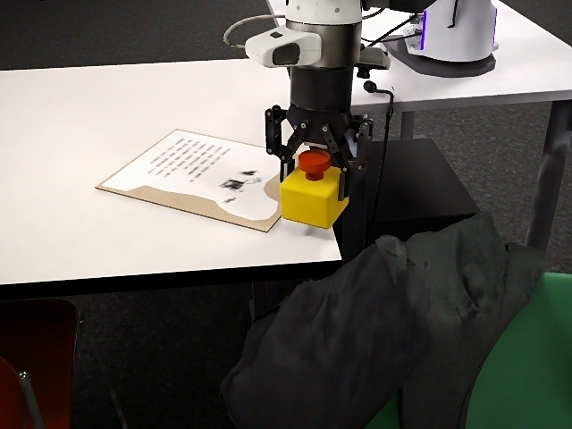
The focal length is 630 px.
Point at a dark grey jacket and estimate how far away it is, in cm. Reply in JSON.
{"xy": [357, 321], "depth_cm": 67.3}
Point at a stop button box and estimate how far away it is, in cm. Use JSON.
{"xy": [305, 203], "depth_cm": 78.4}
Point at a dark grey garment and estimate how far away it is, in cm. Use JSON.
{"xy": [471, 288], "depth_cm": 71.8}
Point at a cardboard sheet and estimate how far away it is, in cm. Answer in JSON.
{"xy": [212, 177], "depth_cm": 95.9}
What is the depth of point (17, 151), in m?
1.049
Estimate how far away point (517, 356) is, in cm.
76.5
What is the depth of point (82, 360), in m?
1.640
